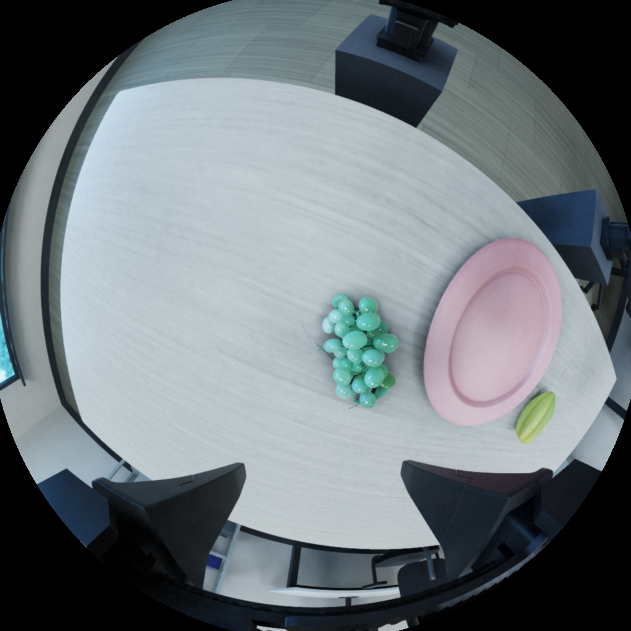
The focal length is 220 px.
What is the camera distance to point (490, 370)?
216mm

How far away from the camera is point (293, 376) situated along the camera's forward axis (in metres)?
0.240

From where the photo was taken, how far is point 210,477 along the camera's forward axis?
2.72 inches

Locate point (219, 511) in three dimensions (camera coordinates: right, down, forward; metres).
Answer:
(-0.041, 0.083, 0.064)

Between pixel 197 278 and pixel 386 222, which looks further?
pixel 197 278

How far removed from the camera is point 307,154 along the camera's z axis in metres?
0.179

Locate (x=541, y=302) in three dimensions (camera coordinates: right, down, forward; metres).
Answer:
(0.297, -0.017, 0.189)

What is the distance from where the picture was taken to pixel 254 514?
35.0 cm

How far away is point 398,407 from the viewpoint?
244 millimetres

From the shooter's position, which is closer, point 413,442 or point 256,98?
point 256,98

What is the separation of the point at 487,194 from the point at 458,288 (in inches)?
4.70

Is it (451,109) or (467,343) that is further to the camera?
(451,109)

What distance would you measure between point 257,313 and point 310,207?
4.62 inches

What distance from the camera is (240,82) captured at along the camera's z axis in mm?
152

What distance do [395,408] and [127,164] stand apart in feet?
1.588

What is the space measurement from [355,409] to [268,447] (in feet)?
0.455

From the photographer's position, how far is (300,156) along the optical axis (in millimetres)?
180
